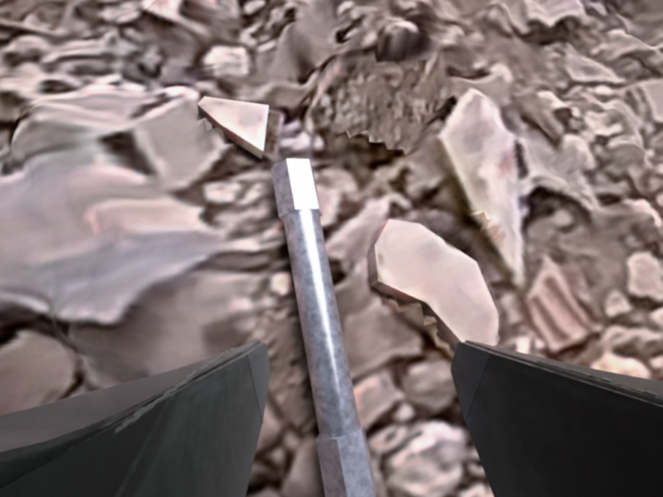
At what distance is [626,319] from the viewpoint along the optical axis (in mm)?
182

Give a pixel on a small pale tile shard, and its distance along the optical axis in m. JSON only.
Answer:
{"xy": [243, 130], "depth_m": 0.155}

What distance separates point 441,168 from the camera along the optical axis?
16.9 centimetres

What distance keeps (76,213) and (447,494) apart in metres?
0.17

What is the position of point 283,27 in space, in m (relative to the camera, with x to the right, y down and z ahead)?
(-0.024, -0.111, 0.180)

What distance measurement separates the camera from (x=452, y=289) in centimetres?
15.1

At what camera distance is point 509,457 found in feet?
0.21

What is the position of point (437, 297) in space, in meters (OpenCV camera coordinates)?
(0.044, 0.020, 0.147)

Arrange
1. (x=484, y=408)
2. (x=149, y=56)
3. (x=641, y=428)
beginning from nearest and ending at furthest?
(x=641, y=428)
(x=484, y=408)
(x=149, y=56)

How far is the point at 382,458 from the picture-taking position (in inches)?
5.52

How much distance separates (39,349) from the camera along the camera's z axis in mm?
123

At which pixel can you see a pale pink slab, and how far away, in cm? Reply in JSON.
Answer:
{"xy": [451, 278], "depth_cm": 15.3}

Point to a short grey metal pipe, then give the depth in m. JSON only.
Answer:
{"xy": [333, 447], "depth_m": 0.120}

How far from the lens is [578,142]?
0.674 ft

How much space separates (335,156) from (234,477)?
0.450ft

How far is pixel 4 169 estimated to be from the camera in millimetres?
128

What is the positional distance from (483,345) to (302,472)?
87 mm

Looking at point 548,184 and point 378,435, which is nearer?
point 378,435

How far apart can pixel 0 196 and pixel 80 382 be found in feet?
0.23

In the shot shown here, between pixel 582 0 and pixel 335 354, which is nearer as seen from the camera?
pixel 335 354
